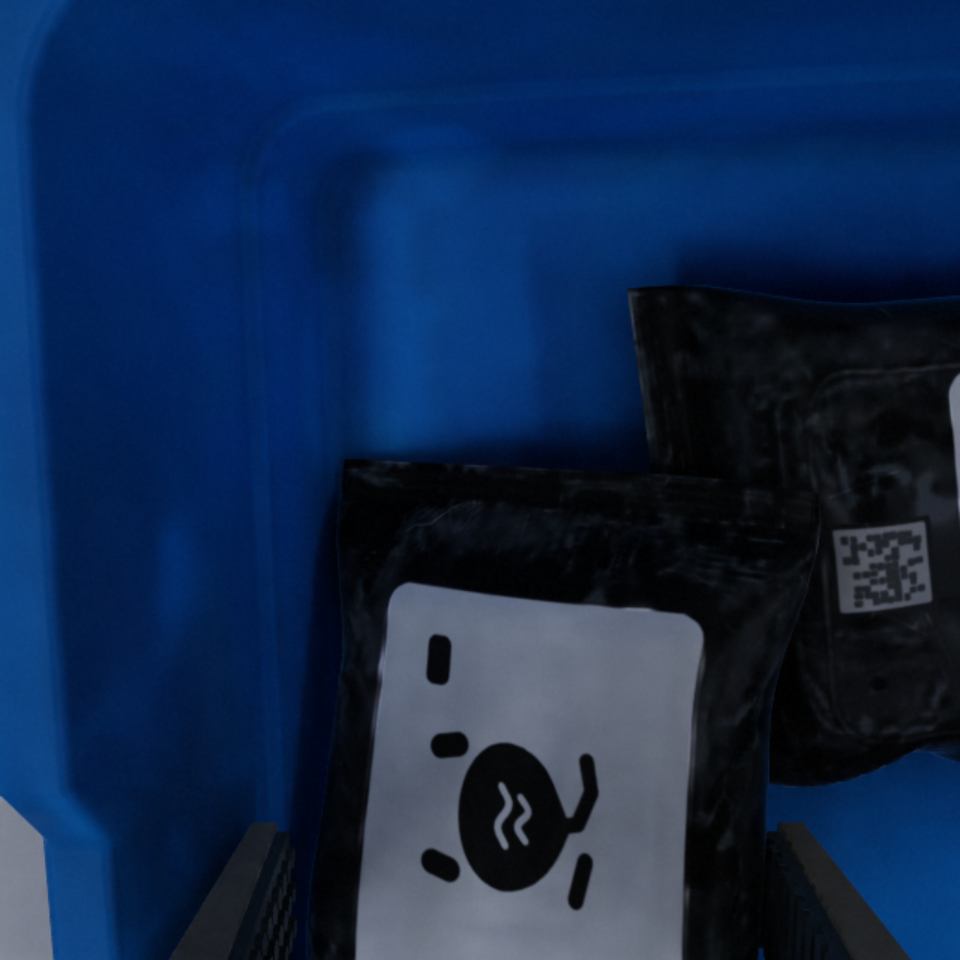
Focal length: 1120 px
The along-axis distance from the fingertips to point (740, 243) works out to 0.8 in.
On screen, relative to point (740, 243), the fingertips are lower.
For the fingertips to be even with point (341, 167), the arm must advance 1.0 in.
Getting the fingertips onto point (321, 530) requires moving 1.5 in left, 2.0 in up and 0.9 in forward.
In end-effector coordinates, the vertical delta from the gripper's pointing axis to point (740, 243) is 4.1 in up.
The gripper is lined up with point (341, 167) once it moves 1.3 in left and 4.6 in up.
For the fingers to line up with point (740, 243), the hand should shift 1.5 in right.
